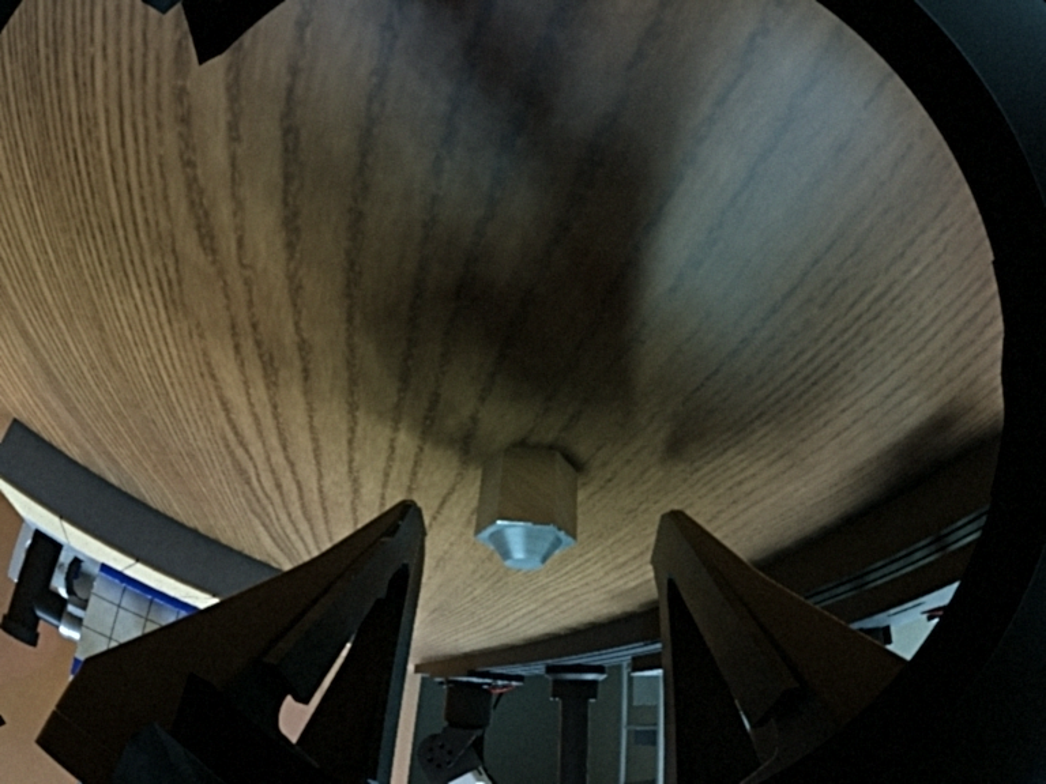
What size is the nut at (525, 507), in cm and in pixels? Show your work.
True span ≈ 3.0 cm
Edges: (525, 449), (525, 570)
Apparent span = 570 − 449 = 121 px
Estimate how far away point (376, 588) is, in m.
0.071
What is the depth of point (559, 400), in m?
0.098
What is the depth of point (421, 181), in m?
0.061
